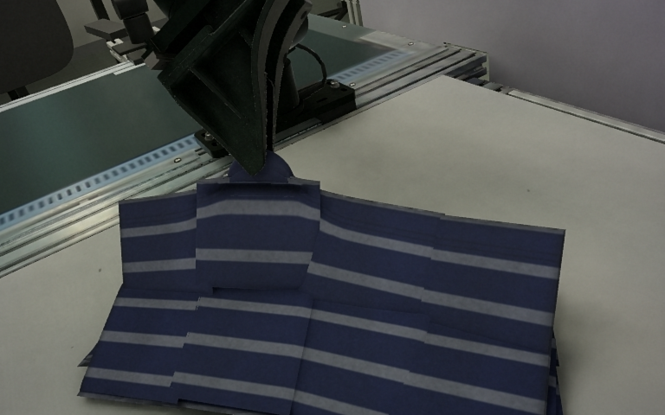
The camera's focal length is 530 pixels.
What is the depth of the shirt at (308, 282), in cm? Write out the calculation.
Real size ≈ 29.9 cm
Opposite edges: (123, 279), (558, 288)
Size in the image = √((558 - 123)² + (288 - 279)²) = 435 px
Depth = focal length × real size / size in the image = 530 × 29.9 / 435 = 36.4 cm
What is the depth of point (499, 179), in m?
0.490
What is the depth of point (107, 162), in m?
0.675
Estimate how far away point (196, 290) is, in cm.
37.1
